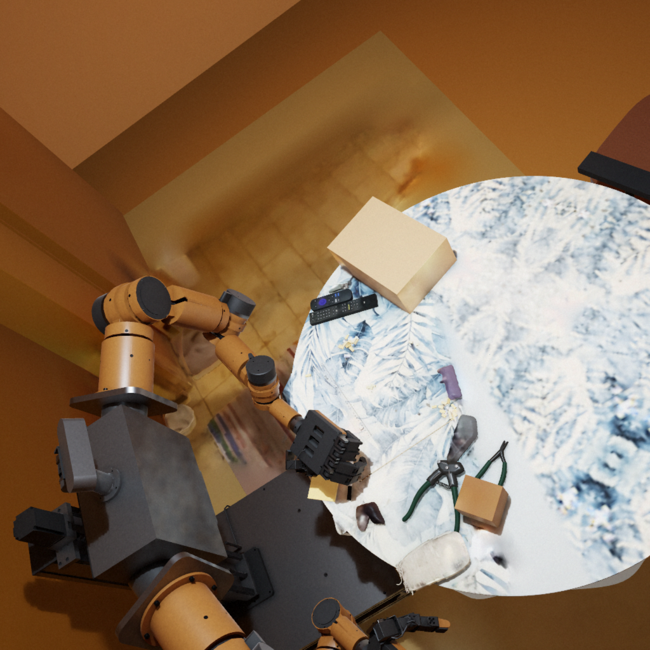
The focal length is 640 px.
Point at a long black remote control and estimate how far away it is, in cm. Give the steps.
Location: (329, 315)
Edge pixels: (309, 319), (377, 299)
Apparent size = sqrt((377 - 309)^2 + (319 - 299)^2) = 71 px
True size ≈ 22.5 cm
Depth = focal length * true size / apparent size = 640 * 22.5 / 71 = 202.8 cm
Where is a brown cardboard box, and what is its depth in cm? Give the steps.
Location: (489, 501)
Edge pixels: (458, 493), (504, 508)
Apparent size = sqrt((504 - 458)^2 + (508 - 493)^2) = 48 px
True size ≈ 11.7 cm
Depth = focal length * true size / apparent size = 640 * 11.7 / 48 = 156.0 cm
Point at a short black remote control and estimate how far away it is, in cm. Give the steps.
Location: (343, 294)
Edge pixels: (310, 306), (352, 293)
Apparent size = sqrt((352 - 310)^2 + (306 - 293)^2) = 44 px
True size ≈ 14.1 cm
Depth = focal length * true size / apparent size = 640 * 14.1 / 44 = 205.1 cm
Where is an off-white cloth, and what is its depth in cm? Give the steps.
Location: (444, 547)
Edge pixels: (399, 576), (465, 546)
Apparent size = sqrt((465 - 399)^2 + (576 - 546)^2) = 72 px
True size ≈ 17.9 cm
Depth = focal length * true size / apparent size = 640 * 17.9 / 72 = 159.1 cm
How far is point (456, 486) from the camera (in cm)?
157.9
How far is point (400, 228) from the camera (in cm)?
187.0
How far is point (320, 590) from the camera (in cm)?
200.3
